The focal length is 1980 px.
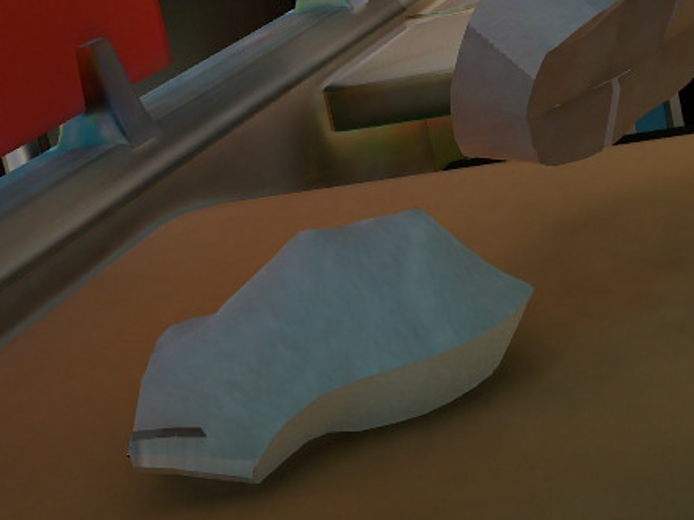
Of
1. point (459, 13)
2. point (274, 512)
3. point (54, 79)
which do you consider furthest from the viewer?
point (459, 13)

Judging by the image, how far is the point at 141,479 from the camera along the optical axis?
2.706 feet

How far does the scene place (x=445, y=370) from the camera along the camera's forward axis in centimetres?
81.5

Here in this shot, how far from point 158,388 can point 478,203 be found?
0.407 metres

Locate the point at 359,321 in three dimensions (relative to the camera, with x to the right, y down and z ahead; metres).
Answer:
(0.005, 0.025, 0.807)

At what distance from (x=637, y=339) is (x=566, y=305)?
0.076 m

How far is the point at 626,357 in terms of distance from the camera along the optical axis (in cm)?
83.9

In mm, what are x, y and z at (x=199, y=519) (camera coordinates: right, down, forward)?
(-57, 100, 764)

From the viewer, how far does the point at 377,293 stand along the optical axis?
81.6 cm

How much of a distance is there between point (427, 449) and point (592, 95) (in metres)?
0.260

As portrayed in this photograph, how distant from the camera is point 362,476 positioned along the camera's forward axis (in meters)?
0.771

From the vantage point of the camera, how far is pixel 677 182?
111.8cm

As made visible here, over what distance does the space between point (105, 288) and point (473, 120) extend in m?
0.302

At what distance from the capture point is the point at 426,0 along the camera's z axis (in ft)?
6.632

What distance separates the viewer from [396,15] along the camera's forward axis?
190.0 centimetres

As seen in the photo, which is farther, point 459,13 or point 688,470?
point 459,13

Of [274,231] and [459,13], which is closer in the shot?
[274,231]
